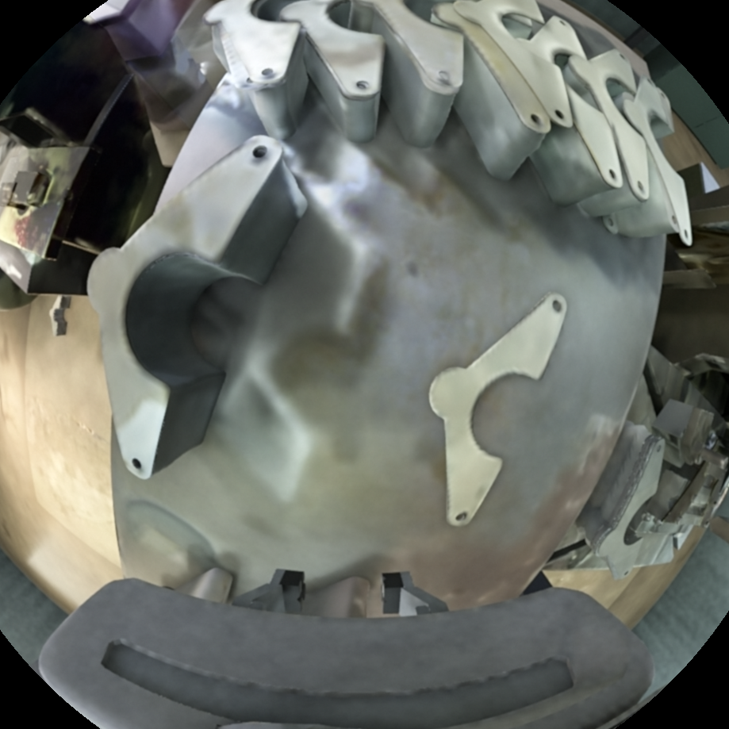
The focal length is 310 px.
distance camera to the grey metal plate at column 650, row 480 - 19.2 centimeters
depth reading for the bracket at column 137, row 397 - 13.1 centimeters
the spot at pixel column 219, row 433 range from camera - 20.5 centimeters
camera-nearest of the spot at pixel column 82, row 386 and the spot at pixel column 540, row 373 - The spot at pixel column 540, row 373
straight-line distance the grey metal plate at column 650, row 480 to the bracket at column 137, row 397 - 41.8 centimeters
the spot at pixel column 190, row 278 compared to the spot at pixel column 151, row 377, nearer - The spot at pixel column 151, row 377
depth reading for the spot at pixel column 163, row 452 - 14.7 centimeters
